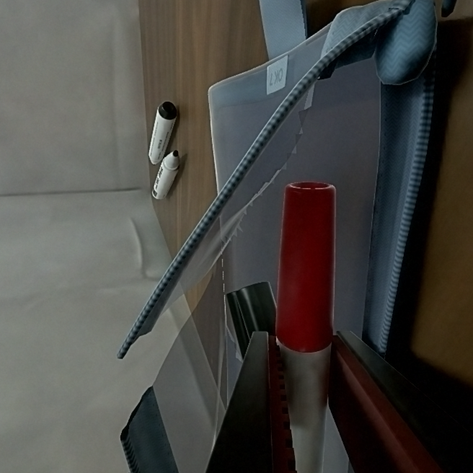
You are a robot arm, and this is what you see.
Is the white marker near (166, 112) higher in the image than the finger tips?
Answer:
Yes.
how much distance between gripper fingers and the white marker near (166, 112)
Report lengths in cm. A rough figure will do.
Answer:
Approximately 24 centimeters.
